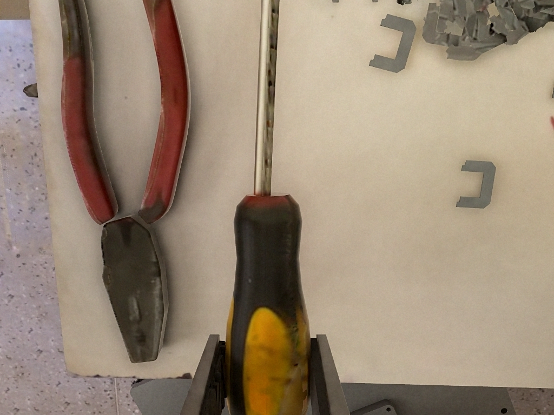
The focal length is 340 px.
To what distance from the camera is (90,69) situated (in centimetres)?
16.8

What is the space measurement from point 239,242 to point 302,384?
56 millimetres

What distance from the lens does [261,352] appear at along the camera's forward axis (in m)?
0.116

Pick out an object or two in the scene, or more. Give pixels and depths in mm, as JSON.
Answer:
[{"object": "loose grey clip", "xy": [397, 24], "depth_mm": 171}, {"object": "red handled pliers", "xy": [138, 299], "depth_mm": 185}]

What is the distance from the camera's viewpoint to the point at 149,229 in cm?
18.4

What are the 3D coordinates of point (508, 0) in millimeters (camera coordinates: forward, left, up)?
(167, -115, 103)

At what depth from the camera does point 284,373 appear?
4.61 inches

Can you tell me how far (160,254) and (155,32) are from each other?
0.368ft

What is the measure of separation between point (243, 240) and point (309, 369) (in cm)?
5.6

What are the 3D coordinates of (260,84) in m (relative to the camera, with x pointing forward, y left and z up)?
(0.114, 0.006, 0.042)

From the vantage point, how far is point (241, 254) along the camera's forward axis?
4.70 inches

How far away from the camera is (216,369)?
0.117 meters

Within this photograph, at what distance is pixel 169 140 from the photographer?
16.6 centimetres

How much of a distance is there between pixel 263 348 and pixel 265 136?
0.237 ft

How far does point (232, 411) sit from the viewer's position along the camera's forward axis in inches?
4.90

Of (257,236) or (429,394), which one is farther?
(429,394)

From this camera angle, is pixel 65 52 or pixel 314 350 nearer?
pixel 314 350

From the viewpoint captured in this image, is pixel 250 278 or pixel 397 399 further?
pixel 397 399
